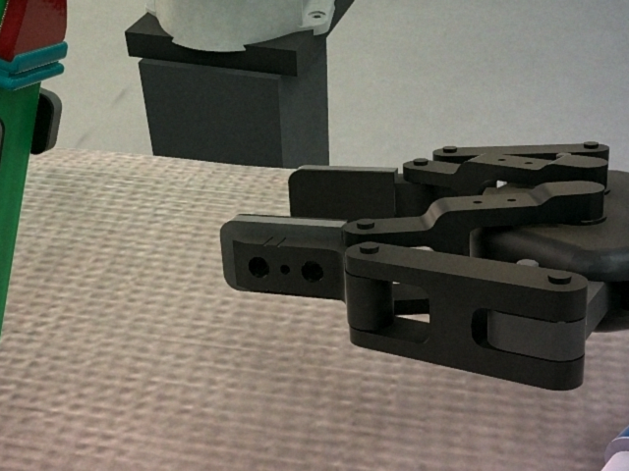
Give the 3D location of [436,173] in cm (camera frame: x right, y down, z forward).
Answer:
(4.0, -2.0, 28.5)

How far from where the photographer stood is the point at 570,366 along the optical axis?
19.5 centimetres

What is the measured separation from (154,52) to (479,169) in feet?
1.966

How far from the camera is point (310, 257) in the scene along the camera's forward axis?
0.239 metres

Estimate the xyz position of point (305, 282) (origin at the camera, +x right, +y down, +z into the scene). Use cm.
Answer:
(-0.3, 1.3, 24.3)

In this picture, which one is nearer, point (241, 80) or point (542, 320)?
point (542, 320)

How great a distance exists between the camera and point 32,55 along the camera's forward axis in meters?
0.269

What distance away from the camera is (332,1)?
0.849 meters

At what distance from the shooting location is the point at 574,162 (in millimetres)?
258

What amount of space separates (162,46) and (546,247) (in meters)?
0.648

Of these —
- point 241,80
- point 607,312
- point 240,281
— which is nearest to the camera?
point 607,312

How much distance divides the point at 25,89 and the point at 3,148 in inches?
0.81

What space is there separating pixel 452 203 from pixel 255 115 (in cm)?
59.3

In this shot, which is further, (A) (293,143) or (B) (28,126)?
(A) (293,143)

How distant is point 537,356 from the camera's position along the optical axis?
19.6 cm

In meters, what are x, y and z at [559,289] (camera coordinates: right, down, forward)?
(0.052, 0.012, 0.190)

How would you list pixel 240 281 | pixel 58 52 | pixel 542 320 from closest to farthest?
pixel 542 320, pixel 240 281, pixel 58 52

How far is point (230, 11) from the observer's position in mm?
771

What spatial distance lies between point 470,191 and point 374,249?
0.240 feet

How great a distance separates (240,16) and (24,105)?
51.0cm

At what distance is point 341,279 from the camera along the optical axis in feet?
0.773

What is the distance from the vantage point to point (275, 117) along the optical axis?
2.644 ft

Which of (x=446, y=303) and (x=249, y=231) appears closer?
(x=446, y=303)
